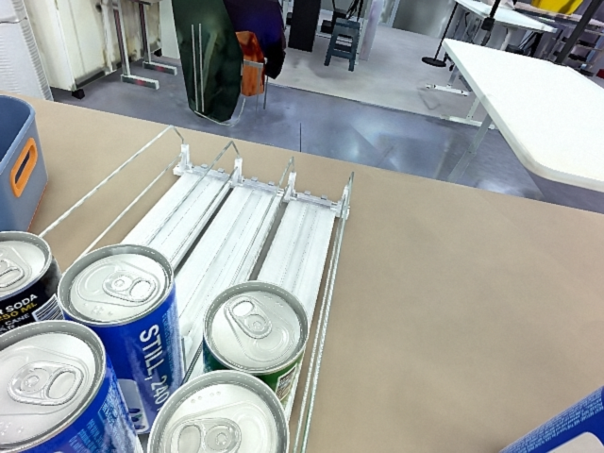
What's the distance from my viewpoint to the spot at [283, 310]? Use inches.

7.2 in

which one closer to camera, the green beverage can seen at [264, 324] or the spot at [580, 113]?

the green beverage can seen at [264, 324]

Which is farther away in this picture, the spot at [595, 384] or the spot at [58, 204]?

the spot at [58, 204]

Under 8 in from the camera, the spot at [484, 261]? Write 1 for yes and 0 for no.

0

